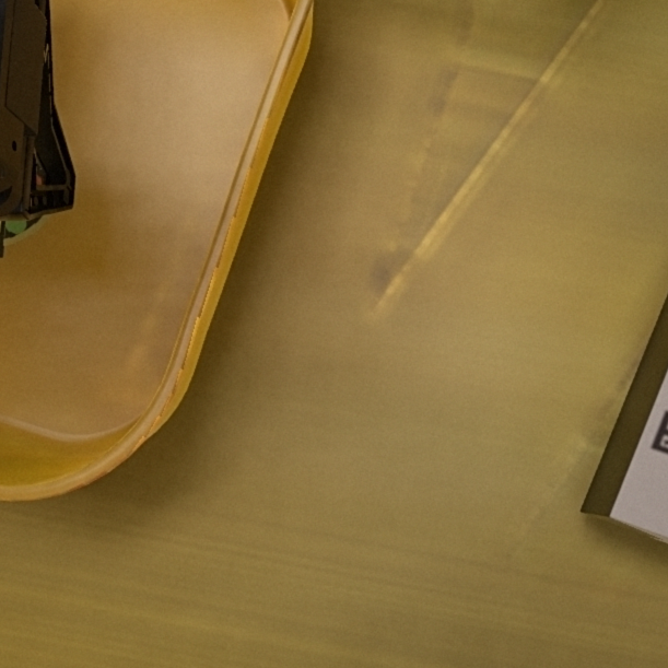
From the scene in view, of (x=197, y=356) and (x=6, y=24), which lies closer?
(x=6, y=24)

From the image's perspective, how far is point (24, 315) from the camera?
30.2cm

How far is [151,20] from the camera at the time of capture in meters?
0.319

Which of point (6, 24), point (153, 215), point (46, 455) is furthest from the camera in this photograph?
point (153, 215)

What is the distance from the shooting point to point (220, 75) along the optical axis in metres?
0.316

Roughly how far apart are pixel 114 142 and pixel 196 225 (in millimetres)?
46

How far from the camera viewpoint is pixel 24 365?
0.299 metres

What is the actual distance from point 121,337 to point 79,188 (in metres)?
0.060

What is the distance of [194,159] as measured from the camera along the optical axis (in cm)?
31.1

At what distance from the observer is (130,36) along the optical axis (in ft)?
1.044

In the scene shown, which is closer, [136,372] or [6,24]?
[6,24]

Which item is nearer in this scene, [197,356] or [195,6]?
[197,356]

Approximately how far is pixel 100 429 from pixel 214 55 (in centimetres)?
14.9

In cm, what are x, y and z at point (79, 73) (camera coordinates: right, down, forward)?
(-9.8, -10.0, 31.6)

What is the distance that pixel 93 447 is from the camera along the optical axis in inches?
11.53

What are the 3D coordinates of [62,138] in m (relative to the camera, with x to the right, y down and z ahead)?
(-0.089, -0.064, 0.270)

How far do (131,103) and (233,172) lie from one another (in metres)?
0.048

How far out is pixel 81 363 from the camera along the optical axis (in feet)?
0.981

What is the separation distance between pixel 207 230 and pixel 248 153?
0.223 ft

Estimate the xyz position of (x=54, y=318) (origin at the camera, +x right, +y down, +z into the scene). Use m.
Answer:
(-0.103, -0.006, 0.302)

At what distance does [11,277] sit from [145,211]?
0.181 ft

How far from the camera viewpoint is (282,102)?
29.2cm

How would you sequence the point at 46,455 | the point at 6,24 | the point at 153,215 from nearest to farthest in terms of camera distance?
the point at 6,24, the point at 46,455, the point at 153,215
